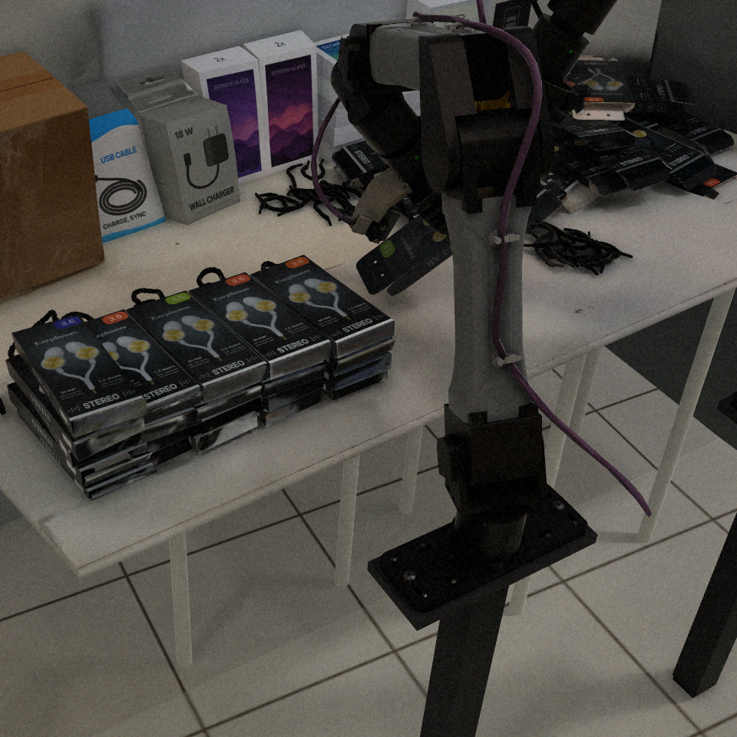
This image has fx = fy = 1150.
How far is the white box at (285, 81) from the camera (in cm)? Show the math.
Actual size ≈ 17.9 cm
Edge pixels: (277, 35), (301, 163)
Size in pixels = √((301 − 277)² + (163 − 35)²) = 130 px
Distance = focal length × actual size ÷ size in pixels = 1150 × 17.9 ÷ 130 = 158.3 cm
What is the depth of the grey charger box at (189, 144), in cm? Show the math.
Actual size ≈ 19.9 cm
Edge pixels: (162, 69), (214, 213)
Size in pixels = √((214 − 162)² + (213 − 69)²) = 153 px
Distance = focal length × actual size ÷ size in pixels = 1150 × 19.9 ÷ 153 = 149.6 cm
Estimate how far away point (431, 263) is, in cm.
128.8
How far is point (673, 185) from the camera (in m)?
1.582
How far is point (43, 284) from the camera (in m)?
1.391
